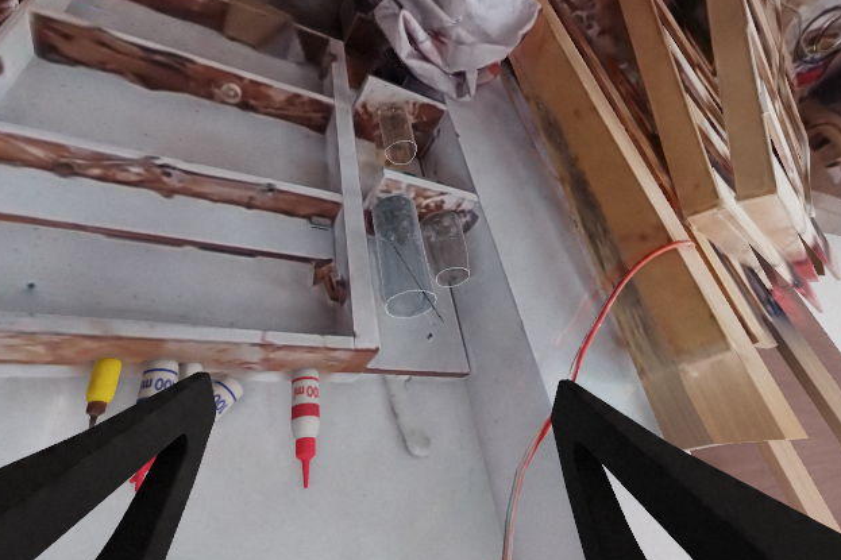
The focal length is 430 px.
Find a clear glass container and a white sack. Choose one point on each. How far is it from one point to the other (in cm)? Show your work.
Clear glass container: pixel (404, 230), depth ≈ 70.7 cm
White sack: pixel (451, 16), depth ≈ 93.9 cm
Offset in the image plane ≈ 48.8 cm
Depth offset = 93.9 - 70.7 = 23.2 cm
Total distance = √(offset in the image plane² + depth offset²) = √(48.8² + 23.2²) = 54.0 cm
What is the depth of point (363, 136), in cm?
99.5
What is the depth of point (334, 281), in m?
0.675
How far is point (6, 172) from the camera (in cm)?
59.2
